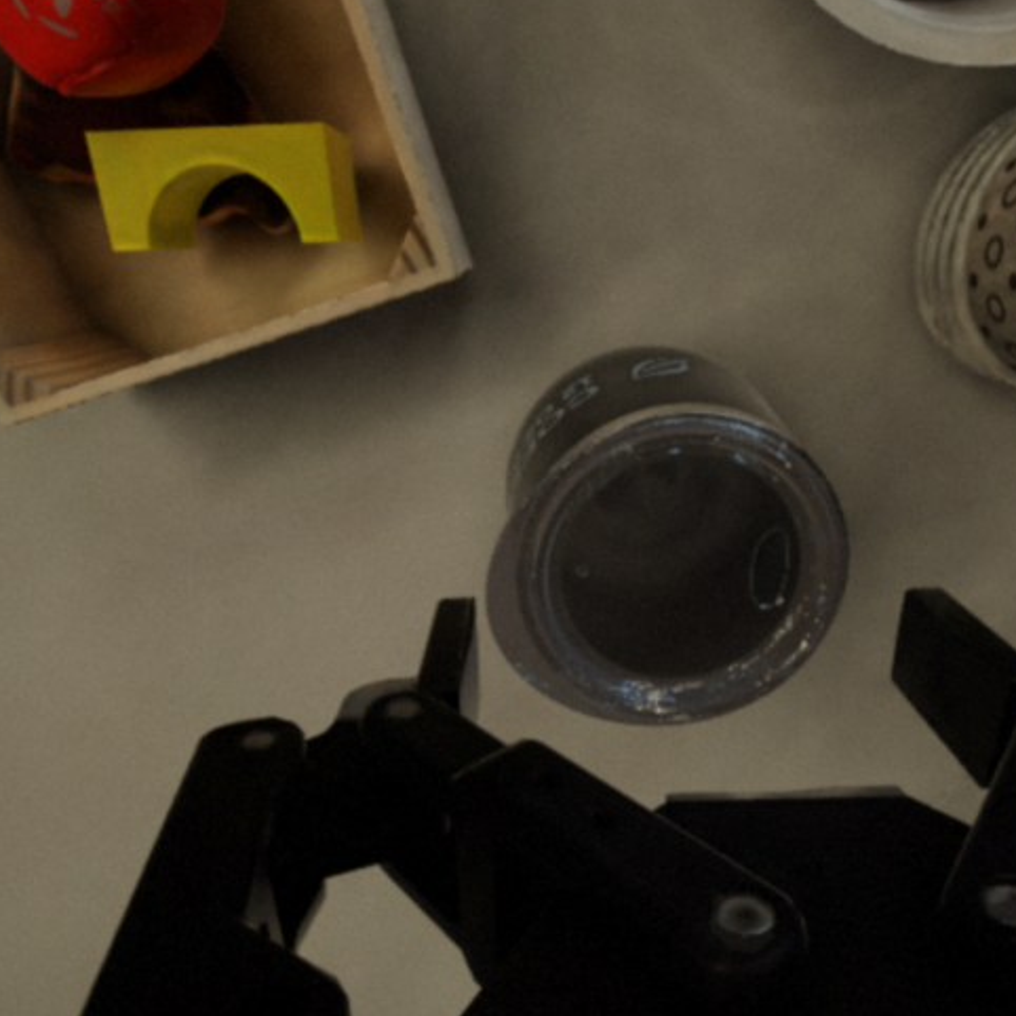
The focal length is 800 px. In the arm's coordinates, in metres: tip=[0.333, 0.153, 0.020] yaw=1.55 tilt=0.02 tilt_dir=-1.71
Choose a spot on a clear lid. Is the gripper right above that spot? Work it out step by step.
Clear lid: pixel (637, 487)
Where the gripper would land: (664, 573)
Gap right in the picture ≈ -0.007 m
Gap up in the picture ≈ 0.021 m
Picture right, in the arm's axes = (cos(yaw), sin(yaw)) = (cos(1.55), sin(1.55)) = (0.021, 1.000)
Picture up, in the arm's axes = (-sin(yaw), cos(yaw)) = (-1.000, 0.021)
Move = gap right · picture right + gap up · picture up = -0.007 · (0.021, 1.000) + 0.021 · (-1.000, 0.021) = (-0.021, -0.007) m
Target = tip + move = (0.333, 0.153) + (-0.021, -0.007) = (0.312, 0.146) m
Length of the move = √((-0.021)² + (-0.007)²) = 0.022 m
Lined up (within 0.02 m)? 0.022 ≥ 0.02, so no
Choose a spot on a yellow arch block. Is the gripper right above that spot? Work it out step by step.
Yellow arch block: pixel (144, 186)
Where the gripper would land: (664, 573)
Gap right in the picture ≈ -0.132 m
Gap up in the picture ≈ 0.086 m
Picture right, in the arm's axes = (cos(yaw), sin(yaw)) = (cos(1.55), sin(1.55)) = (0.021, 1.000)
Picture up, in the arm's axes = (-sin(yaw), cos(yaw)) = (-1.000, 0.021)
Move = gap right · picture right + gap up · picture up = -0.132 · (0.021, 1.000) + 0.086 · (-1.000, 0.021) = (-0.089, -0.130) m
Target = tip + move = (0.333, 0.153) + (-0.089, -0.130) = (0.244, 0.023) m
Length of the move = √((-0.089)² + (-0.130)²) = 0.158 m
Lined up (within 0.02 m)? 0.158 ≥ 0.02, so no
